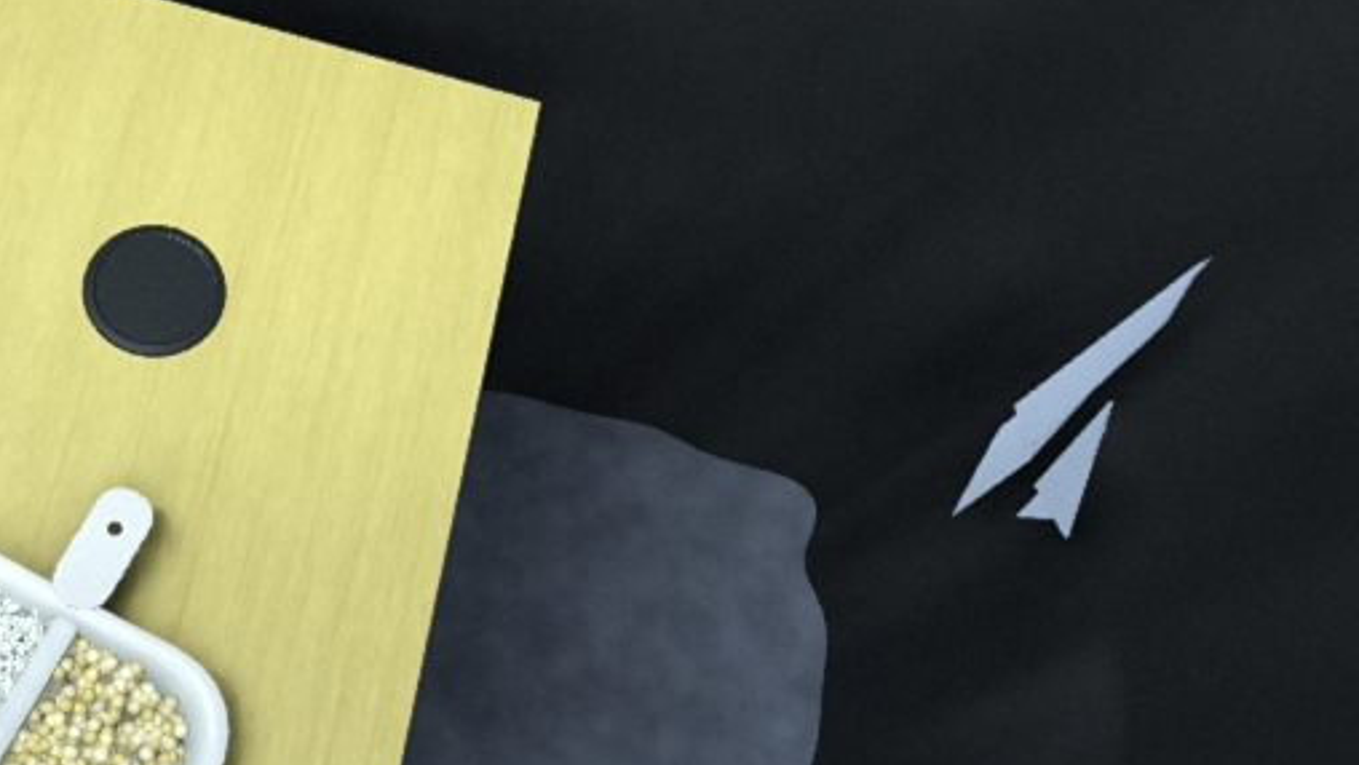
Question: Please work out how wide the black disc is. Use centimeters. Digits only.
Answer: 6.1

